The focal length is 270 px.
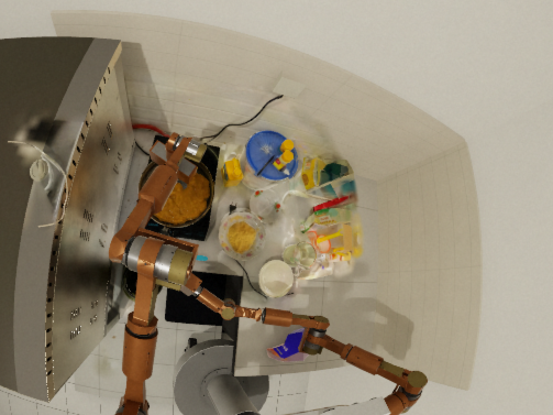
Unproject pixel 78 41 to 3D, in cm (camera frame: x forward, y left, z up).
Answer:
(43.6, 46.5, 41.0)

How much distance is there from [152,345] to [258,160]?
77.1 cm

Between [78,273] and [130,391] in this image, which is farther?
[78,273]

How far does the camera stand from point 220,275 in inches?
65.90

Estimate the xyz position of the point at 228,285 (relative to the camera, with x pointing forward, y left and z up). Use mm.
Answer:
(1616, 298, -489)

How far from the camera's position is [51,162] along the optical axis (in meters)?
0.377

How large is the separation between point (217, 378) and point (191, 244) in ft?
3.623

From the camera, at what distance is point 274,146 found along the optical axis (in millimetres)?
1070

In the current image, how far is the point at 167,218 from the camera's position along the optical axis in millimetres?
878

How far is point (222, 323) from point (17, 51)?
1720 millimetres

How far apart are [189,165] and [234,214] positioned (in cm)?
37.3

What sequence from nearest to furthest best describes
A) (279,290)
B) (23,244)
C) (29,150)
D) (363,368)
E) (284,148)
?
(23,244), (29,150), (363,368), (284,148), (279,290)

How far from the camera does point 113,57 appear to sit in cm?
47.8

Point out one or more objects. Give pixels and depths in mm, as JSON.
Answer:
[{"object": "frying pan", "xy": [205, 174], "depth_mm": 957}, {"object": "clear cup", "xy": [299, 252], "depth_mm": 1211}, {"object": "grey metal cabinet", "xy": [36, 297], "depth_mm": 319}, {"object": "white floral plate", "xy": [230, 218], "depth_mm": 1098}]

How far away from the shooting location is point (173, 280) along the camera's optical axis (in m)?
0.404

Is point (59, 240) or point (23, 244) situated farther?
point (59, 240)

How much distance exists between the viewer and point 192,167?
2.565 feet

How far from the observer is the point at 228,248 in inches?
42.16
